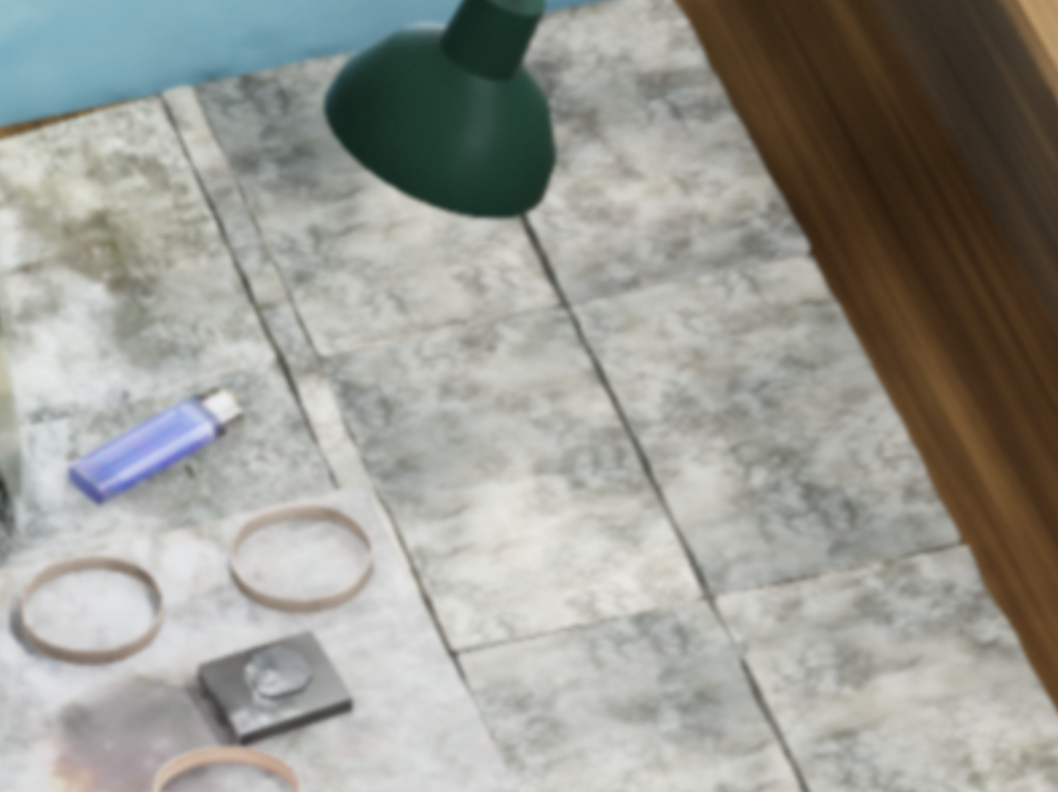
- Width across the dark metal block at (x=267, y=680), please.
- 0.05 meters
- Could you estimate how far the copper-coloured ring at (x=194, y=755) is from the camera?
- 3.46 meters
- How far is the dark metal block at (x=267, y=680) from where the picture was taken?
- 3.48 meters
